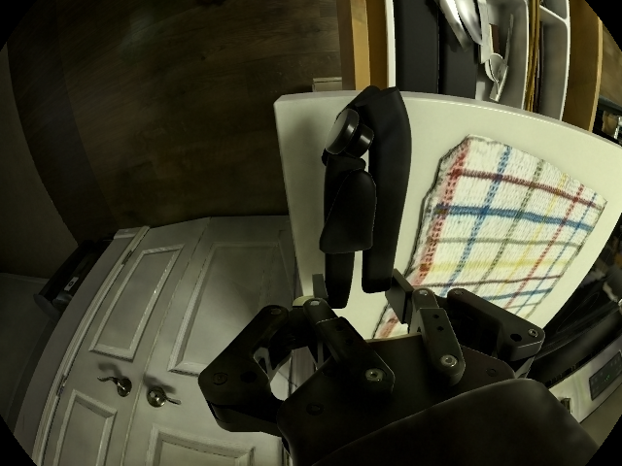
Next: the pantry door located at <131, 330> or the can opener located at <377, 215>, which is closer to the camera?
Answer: The can opener is closer.
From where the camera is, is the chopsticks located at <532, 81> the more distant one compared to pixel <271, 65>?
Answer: nope
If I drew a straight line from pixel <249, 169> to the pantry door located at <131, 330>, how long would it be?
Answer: About 85.6cm.
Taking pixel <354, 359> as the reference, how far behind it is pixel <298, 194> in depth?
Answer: Pixel <298, 194> is farther by 8.7cm.
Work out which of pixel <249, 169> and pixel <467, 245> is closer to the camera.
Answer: That's pixel <467, 245>.
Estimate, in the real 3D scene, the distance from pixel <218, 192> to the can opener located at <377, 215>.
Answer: My estimate is 118.5cm.
